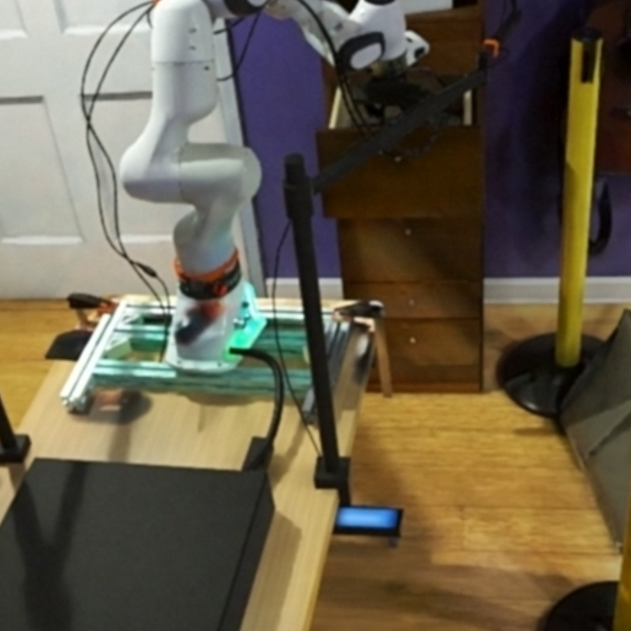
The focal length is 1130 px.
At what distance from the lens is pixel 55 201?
3.413 metres

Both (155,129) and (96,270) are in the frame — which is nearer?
(155,129)

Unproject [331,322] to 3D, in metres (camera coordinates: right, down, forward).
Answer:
(0.031, 0.014, 2.191)

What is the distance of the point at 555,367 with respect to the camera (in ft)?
10.140

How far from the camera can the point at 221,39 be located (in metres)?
2.979

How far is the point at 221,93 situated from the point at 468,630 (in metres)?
1.550

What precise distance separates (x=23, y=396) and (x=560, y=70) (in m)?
1.770

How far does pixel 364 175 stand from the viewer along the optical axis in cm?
246.1

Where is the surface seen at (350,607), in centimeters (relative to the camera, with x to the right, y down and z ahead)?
(8.1, 68.1, 261.8)

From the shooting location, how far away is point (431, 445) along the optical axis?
9.834 ft

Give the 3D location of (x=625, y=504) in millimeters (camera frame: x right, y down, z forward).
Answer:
(744, 454, 2714)

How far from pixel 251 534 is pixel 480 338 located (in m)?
1.420

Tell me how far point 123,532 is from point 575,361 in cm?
167.6

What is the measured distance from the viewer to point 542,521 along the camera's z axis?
2762 mm

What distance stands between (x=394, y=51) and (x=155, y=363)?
796mm

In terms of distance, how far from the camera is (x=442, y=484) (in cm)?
288.7

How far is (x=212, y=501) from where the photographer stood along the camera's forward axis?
1792 mm

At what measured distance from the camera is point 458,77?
267.9 cm

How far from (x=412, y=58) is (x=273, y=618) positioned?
121.3 cm
